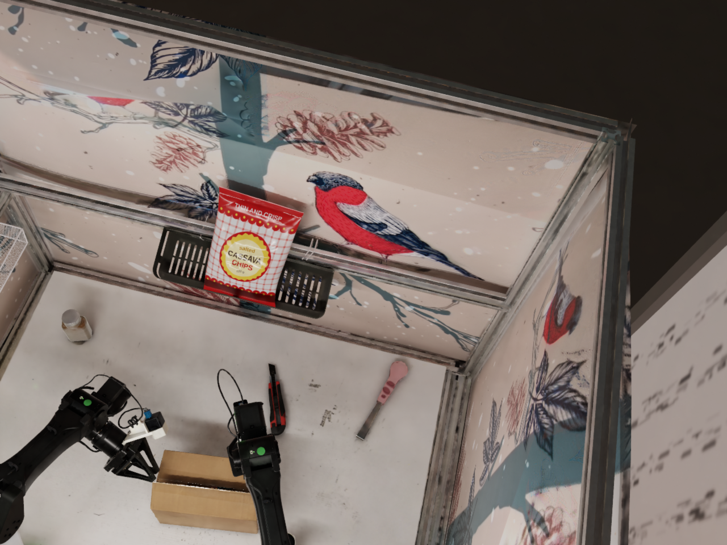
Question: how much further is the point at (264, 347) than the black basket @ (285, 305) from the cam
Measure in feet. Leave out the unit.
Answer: 0.9

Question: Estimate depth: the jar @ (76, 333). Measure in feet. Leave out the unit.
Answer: 6.2

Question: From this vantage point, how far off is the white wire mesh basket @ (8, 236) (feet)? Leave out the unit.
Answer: 5.6

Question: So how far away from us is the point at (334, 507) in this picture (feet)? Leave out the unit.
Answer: 5.9

